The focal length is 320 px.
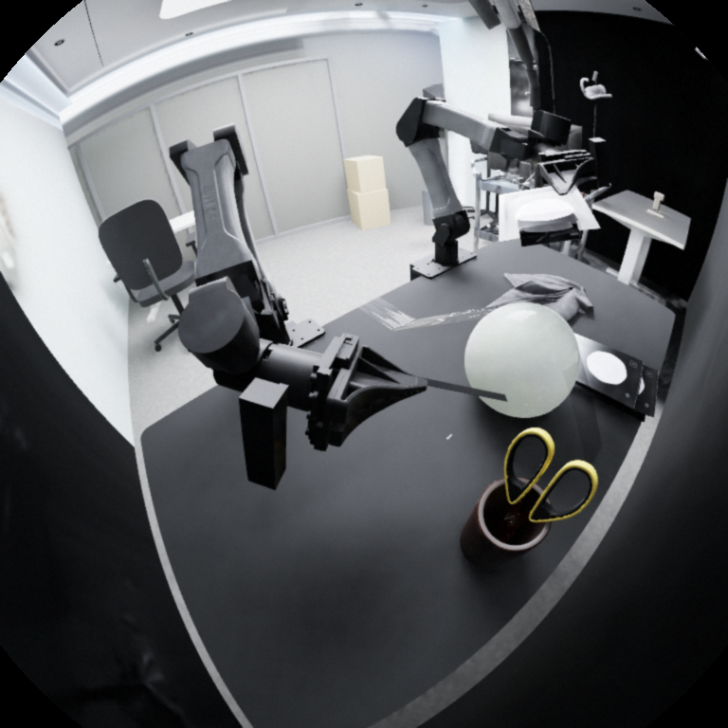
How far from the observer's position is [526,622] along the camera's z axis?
0.74 metres

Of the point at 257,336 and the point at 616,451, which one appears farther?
the point at 616,451

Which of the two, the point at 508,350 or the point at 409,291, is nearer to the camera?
the point at 508,350

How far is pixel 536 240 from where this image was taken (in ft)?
1.10

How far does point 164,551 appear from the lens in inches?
41.19

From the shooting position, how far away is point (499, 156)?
153.1cm

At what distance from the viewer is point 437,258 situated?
789mm

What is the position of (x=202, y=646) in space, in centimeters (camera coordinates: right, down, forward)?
(-61.7, 108.0, 75.0)

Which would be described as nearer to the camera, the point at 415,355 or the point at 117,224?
the point at 415,355

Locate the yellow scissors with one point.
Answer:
[511,481]

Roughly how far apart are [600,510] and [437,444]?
1.14 m

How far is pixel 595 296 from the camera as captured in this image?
0.65 metres

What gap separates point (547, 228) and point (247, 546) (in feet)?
1.82

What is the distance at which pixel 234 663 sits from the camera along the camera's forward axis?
0.764 ft

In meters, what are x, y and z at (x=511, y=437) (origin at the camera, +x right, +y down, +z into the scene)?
(0.216, 0.108, 0.422)

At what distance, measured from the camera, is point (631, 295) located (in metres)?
0.64

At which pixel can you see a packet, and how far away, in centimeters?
[518, 217], 35.8 centimeters

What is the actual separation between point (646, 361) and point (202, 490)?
0.86 metres

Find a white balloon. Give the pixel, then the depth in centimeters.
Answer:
[518, 335], 35.3 centimeters

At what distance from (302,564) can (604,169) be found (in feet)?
2.53
